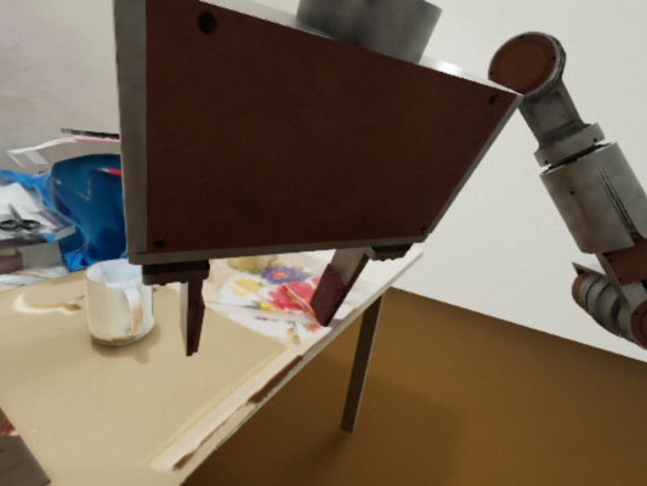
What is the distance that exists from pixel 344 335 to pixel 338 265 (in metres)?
1.749

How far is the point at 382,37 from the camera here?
0.096 m

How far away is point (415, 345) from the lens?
6.242 feet

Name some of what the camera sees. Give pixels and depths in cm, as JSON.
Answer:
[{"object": "long dark ruler", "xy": [5, 468], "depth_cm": 25.2}, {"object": "mug", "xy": [117, 280], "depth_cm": 45.6}]

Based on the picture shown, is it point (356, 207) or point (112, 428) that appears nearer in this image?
point (356, 207)

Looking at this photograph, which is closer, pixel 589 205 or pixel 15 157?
pixel 589 205

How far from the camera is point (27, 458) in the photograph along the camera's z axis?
263 millimetres

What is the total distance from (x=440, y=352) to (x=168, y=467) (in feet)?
5.979

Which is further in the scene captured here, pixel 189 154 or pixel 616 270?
pixel 616 270

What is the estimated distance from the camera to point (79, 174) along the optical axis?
1.859ft

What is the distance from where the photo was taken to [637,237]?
0.367 meters

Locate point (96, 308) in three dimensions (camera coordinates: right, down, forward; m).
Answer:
(-0.291, 0.083, 0.392)

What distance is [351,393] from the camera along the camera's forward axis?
1213mm

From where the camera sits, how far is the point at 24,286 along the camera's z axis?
51.0 cm

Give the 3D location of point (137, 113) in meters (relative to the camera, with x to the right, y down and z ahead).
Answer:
(-0.048, -0.033, 0.079)

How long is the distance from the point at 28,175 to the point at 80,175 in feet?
1.202

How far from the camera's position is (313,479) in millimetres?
1065

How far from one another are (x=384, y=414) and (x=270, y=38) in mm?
1529
